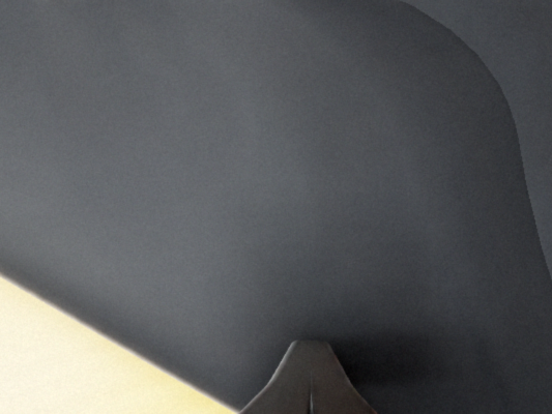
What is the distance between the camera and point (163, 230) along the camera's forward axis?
10.3cm

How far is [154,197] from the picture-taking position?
0.104 m

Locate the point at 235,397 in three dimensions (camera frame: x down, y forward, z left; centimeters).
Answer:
(4.5, 10.4, 0.9)

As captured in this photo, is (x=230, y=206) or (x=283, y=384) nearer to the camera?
(x=283, y=384)

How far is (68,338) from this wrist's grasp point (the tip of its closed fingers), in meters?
0.065

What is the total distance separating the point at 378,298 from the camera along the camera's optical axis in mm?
99

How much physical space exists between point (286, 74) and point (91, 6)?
0.053 meters

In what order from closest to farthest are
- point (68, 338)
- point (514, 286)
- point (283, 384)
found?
point (283, 384), point (514, 286), point (68, 338)

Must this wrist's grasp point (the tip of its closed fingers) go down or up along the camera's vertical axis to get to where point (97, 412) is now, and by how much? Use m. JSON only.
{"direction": "down", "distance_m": 0.019}

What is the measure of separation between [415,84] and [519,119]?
2.8cm

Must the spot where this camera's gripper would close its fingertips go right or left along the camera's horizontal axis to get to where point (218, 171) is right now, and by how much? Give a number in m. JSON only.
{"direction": "left", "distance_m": 0.022}

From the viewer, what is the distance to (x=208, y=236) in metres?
0.102

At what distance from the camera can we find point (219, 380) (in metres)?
0.103

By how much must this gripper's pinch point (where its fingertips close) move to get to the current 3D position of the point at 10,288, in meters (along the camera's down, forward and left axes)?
(-0.013, 0.007, 0.081)

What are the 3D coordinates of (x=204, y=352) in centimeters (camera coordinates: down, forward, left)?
(3.4, 10.3, 1.6)

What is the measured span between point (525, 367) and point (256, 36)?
0.096 m

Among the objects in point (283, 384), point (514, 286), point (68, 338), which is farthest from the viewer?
point (68, 338)

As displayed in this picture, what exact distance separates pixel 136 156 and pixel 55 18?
0.042 m

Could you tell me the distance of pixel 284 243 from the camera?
0.329 ft

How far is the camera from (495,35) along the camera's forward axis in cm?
10.6

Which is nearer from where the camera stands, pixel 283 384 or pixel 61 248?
pixel 283 384

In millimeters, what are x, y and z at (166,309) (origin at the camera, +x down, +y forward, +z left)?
(24, 104, 25)

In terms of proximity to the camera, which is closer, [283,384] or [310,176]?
[283,384]

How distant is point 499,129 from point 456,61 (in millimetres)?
19

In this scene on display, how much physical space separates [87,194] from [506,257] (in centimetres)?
9.9

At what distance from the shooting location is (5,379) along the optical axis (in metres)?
0.120

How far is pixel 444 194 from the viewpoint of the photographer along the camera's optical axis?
0.101 m
